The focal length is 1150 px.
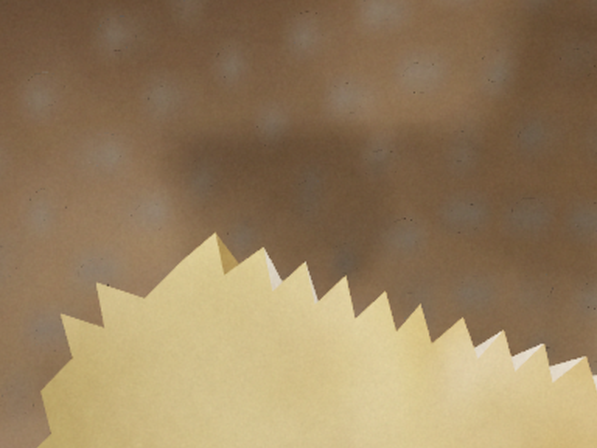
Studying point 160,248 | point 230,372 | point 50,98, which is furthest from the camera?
point 160,248

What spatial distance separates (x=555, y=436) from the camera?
0.110m

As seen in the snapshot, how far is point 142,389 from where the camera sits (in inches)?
4.02

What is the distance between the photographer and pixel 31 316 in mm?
178

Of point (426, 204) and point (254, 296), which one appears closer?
point (254, 296)

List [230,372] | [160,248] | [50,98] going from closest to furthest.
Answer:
[230,372], [50,98], [160,248]

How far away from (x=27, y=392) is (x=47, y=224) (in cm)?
2.9

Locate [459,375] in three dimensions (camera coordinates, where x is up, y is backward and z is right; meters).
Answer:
(-0.015, -0.109, 0.015)

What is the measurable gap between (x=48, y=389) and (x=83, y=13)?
0.064 metres

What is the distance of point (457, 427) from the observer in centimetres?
10.8

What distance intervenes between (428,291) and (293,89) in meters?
0.045

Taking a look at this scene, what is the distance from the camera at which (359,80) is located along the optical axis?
0.174 m

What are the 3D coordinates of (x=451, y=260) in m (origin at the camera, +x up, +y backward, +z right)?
(-0.006, -0.192, 0.026)

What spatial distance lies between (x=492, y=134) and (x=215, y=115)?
0.044 metres

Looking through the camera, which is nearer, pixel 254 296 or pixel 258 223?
pixel 254 296

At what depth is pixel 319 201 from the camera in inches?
7.27

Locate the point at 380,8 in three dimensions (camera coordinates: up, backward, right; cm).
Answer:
(3.1, -16.6, 1.2)

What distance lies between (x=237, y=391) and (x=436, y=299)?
0.098 meters

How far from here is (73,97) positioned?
6.37 inches

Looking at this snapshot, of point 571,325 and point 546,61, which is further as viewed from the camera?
point 571,325

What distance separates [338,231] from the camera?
188 millimetres

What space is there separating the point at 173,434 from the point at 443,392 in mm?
26

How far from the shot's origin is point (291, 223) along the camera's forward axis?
0.186m
